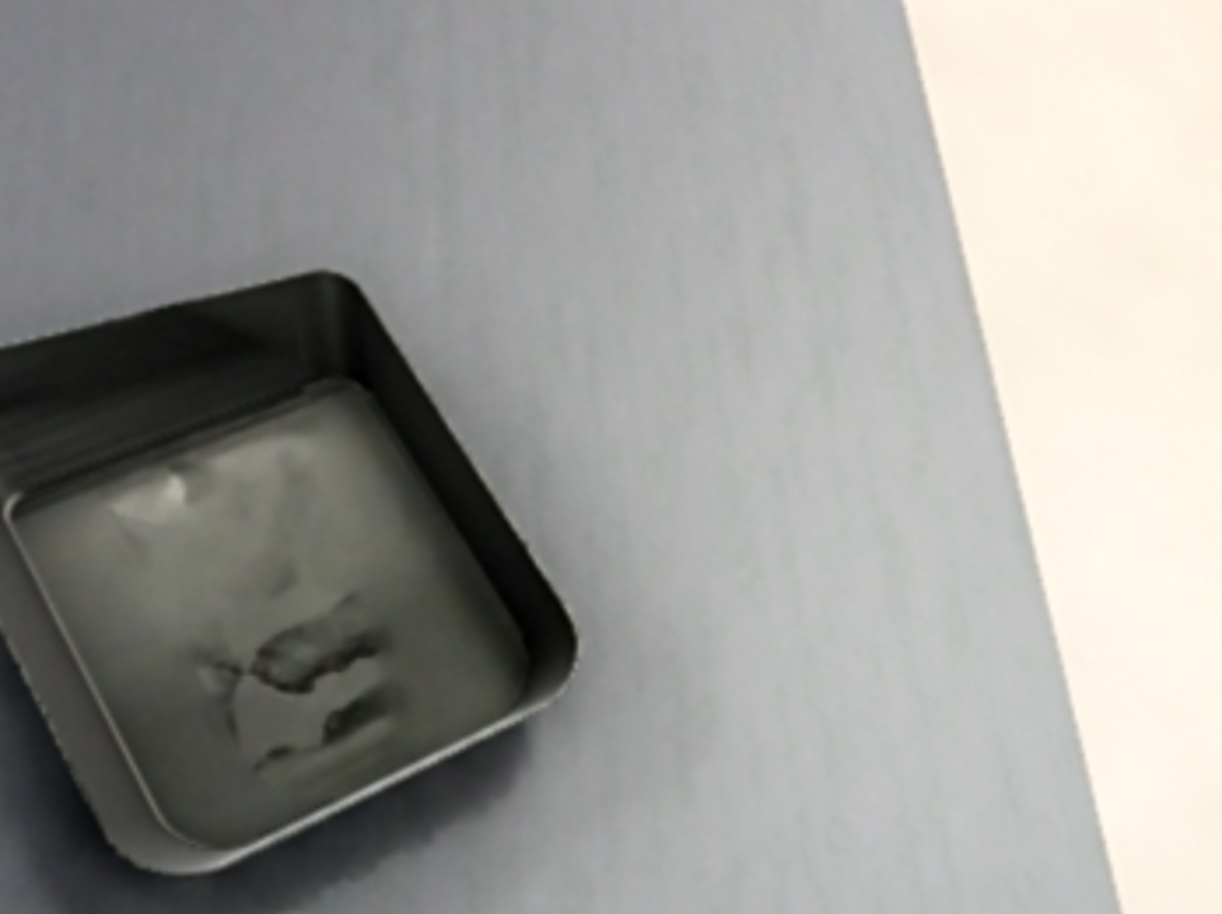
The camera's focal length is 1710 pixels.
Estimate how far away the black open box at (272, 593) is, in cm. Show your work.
Physical size ≈ 13.8 cm
Endpoints: (130, 315), (374, 794)
Size in pixels = √((374 − 130)² + (794 − 315)²) = 538 px
Distance = focal length × physical size / size in pixels = 1710 × 13.8 / 538 = 43.9 cm
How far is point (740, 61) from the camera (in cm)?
55.8
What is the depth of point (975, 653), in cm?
46.2
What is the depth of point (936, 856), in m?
0.43
